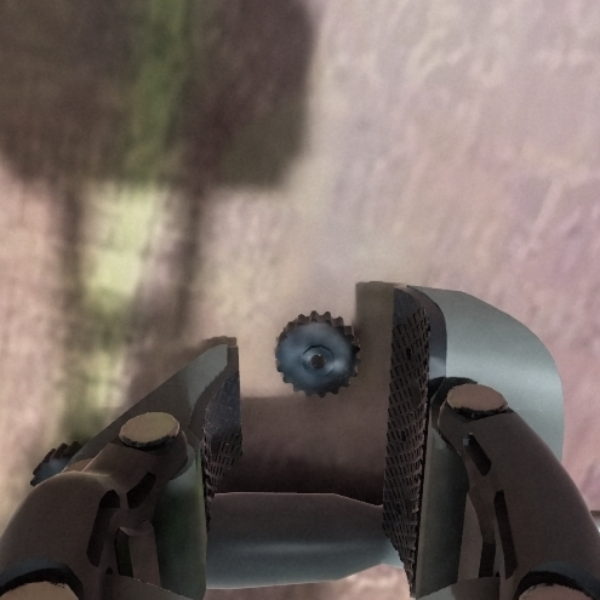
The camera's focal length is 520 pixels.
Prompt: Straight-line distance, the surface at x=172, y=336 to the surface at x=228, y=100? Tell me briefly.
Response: Estimated: 6.0 cm.

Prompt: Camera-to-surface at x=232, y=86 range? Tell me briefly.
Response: The depth is 11.6 cm.

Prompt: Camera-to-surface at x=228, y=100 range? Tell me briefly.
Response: I'd say 11.7 cm.

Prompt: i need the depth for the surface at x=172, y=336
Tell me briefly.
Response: It's roughly 13.6 cm from the lens.

